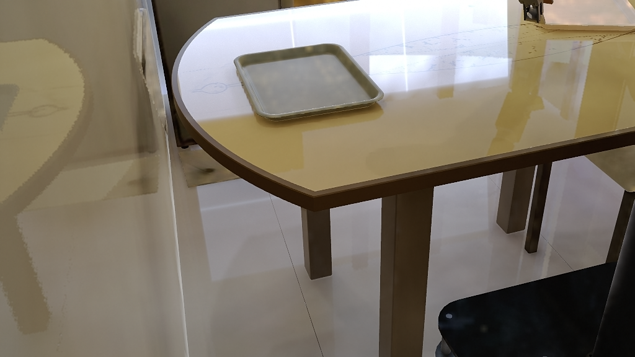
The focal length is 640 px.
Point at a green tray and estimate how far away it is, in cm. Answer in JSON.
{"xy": [310, 67], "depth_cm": 128.1}
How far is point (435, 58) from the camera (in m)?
1.300
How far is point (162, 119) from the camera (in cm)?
237.0
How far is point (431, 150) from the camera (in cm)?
98.6
